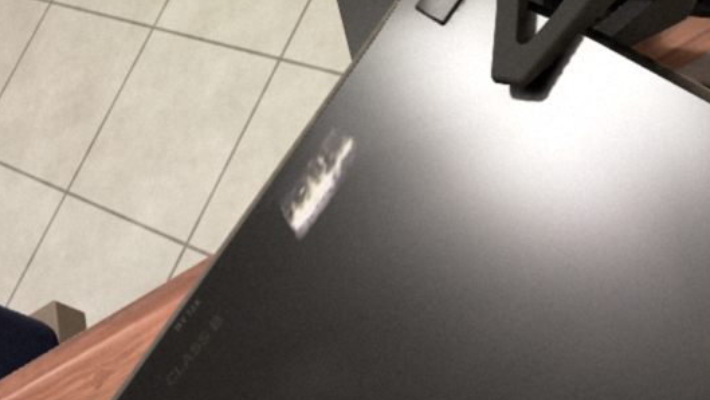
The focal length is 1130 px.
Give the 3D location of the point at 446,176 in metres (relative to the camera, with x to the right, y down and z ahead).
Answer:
(0.033, -0.009, 0.412)

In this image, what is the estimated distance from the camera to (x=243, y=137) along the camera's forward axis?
1.878 meters

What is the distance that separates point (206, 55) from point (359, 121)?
1.604 m

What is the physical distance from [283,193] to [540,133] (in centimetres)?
12.0

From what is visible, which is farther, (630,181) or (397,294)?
(397,294)

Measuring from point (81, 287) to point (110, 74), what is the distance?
43.4 cm

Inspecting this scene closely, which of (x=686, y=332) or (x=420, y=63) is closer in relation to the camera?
(x=686, y=332)

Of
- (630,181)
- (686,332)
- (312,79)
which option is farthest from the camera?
(312,79)

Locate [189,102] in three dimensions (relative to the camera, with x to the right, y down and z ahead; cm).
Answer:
(-28.9, -17.1, 199.2)

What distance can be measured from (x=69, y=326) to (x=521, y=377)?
1.344 m

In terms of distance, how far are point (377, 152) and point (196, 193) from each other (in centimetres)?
147.7

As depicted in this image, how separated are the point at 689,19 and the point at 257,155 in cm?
137.9

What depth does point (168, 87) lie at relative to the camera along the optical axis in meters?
2.043

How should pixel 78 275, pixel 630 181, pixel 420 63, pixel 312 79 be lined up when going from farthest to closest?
pixel 78 275 → pixel 312 79 → pixel 420 63 → pixel 630 181

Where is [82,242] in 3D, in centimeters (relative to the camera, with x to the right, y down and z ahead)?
(-47.9, 7.4, 201.2)

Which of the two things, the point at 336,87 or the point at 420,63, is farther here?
the point at 336,87

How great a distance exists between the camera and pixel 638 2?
1.358 ft

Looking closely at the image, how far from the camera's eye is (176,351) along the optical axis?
47.0 cm

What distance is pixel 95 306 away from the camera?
1925mm

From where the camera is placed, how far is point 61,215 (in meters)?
2.077

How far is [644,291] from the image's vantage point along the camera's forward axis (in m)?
0.345

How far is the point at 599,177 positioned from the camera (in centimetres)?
37.0

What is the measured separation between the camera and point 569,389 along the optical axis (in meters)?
0.349
